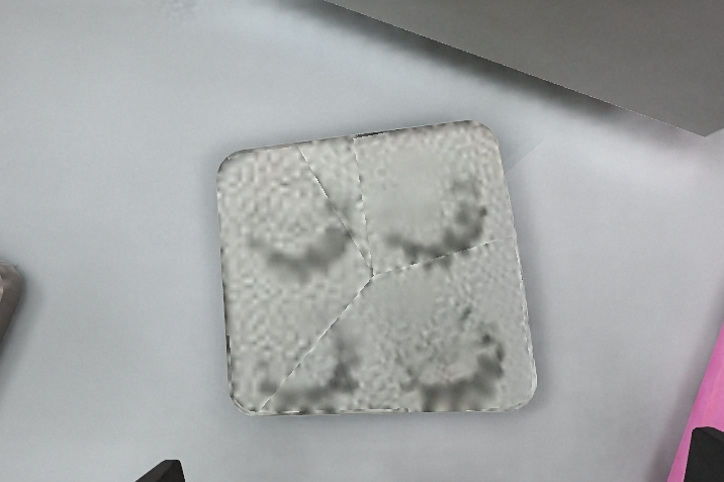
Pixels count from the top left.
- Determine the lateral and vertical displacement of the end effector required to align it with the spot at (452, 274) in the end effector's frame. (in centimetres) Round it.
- I'd say 1 cm to the right and 1 cm up.
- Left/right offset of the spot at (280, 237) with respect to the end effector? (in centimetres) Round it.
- Just about 3 cm to the left.
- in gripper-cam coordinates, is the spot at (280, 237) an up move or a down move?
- Up, as the camera sees it.
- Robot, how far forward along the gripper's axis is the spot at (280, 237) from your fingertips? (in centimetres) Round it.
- I'd say 6 cm.
